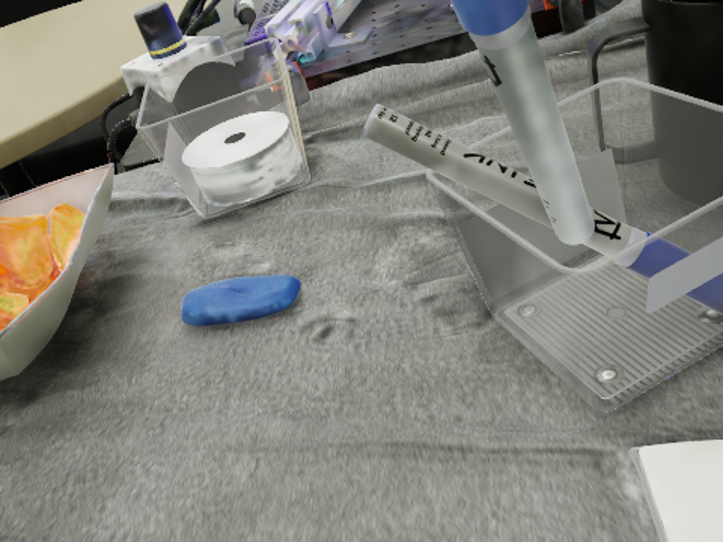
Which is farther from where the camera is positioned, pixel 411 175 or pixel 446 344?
pixel 411 175

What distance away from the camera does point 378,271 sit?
385 millimetres

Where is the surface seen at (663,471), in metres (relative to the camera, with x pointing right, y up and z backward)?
(0.099, -0.066, -0.232)

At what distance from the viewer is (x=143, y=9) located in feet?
2.077

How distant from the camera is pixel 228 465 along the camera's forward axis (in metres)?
0.299

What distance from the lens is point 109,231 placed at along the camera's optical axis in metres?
0.521

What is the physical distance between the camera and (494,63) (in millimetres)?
172

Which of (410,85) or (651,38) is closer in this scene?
(651,38)

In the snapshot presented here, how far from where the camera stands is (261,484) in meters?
0.286

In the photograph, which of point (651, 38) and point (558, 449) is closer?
point (558, 449)

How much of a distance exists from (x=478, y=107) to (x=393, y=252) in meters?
0.175

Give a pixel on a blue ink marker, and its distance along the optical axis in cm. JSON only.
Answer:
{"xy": [457, 169], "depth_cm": 27.5}

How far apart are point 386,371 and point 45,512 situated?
0.528 ft

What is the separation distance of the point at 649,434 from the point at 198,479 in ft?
0.592

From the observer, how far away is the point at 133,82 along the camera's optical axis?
0.660 meters

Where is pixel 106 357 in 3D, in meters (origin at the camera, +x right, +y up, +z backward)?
(-0.141, -0.048, -0.388)

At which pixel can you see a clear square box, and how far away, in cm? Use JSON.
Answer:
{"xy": [226, 106], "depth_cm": 43.6}

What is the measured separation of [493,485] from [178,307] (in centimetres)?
22.6

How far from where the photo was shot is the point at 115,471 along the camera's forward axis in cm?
31.8
